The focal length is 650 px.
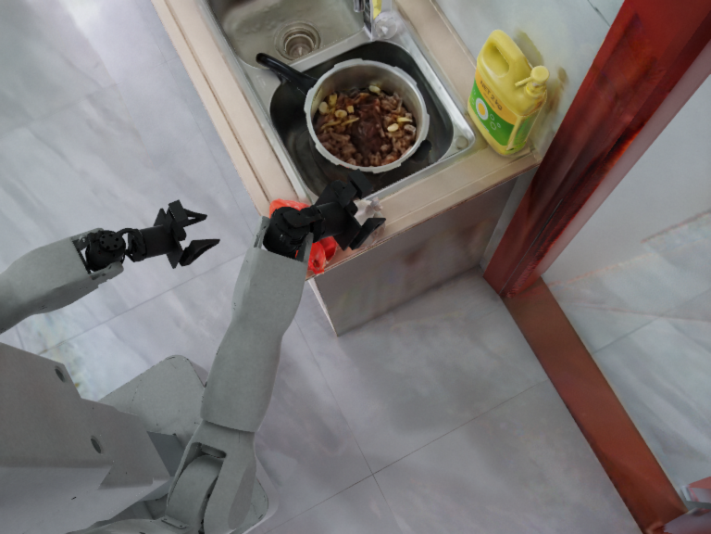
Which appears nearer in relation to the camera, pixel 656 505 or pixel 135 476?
pixel 135 476

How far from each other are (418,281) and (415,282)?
1.7 centimetres

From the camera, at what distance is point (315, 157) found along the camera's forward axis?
1462 mm

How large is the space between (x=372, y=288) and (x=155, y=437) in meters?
0.644

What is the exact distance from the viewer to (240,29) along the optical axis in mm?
1660

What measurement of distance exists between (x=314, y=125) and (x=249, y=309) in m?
0.612

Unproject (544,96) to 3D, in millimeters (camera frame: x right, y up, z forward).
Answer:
(330, 296, 1130)

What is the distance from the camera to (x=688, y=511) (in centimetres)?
183.9

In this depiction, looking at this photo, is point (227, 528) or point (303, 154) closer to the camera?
point (227, 528)

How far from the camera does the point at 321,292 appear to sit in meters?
1.505

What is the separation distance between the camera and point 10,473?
0.705 meters

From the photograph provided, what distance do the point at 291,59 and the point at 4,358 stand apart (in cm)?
107.4

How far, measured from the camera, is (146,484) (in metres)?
1.234

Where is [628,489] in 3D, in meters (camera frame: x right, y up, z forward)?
(0.783, -0.639, 1.862)

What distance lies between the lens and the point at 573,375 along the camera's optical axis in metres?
1.963

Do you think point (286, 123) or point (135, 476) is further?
point (286, 123)

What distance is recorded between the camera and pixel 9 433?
0.713 m
